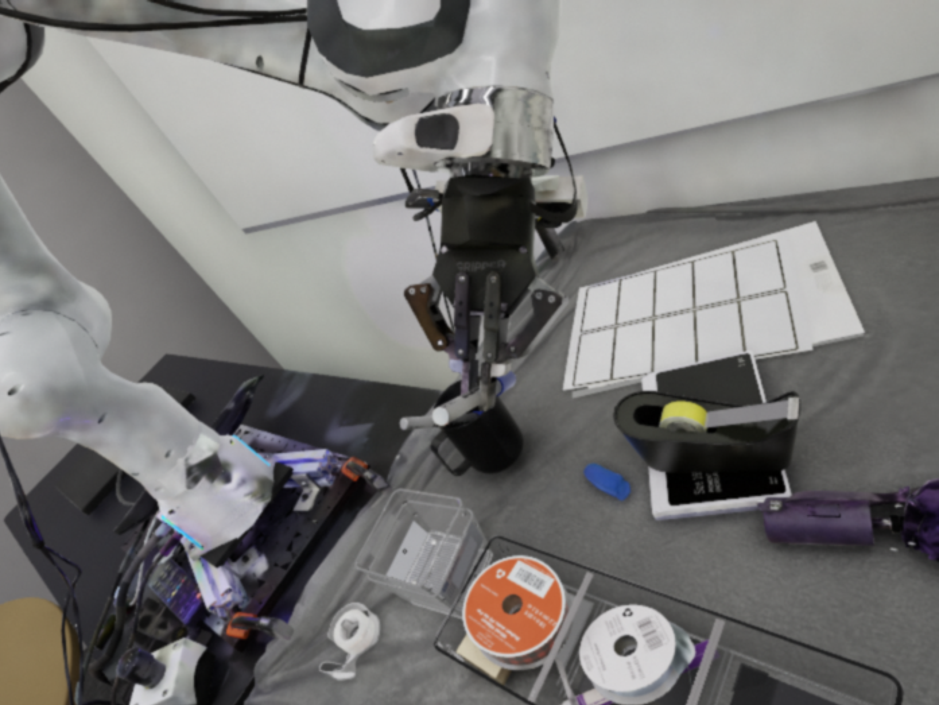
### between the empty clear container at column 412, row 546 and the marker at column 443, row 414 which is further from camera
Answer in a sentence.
The empty clear container sits farther back.

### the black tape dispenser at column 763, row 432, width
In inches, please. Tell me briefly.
2.8 inches

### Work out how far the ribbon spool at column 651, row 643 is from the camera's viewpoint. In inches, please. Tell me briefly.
About 18.5 inches from the camera.

